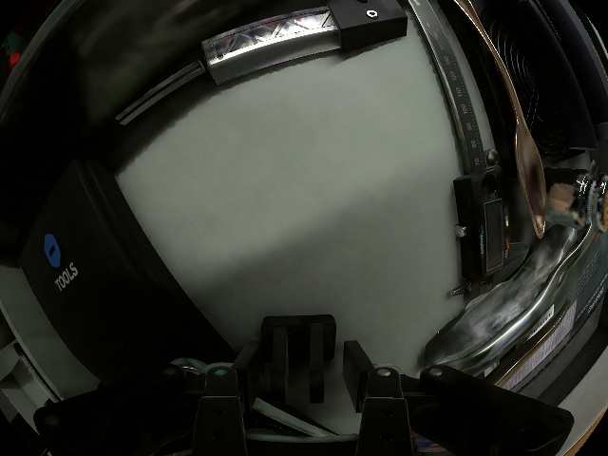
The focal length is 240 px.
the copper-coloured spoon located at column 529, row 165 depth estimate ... 9.7 centimeters
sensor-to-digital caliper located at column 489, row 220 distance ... 10.3 centimeters
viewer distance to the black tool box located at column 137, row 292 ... 9.6 centimeters
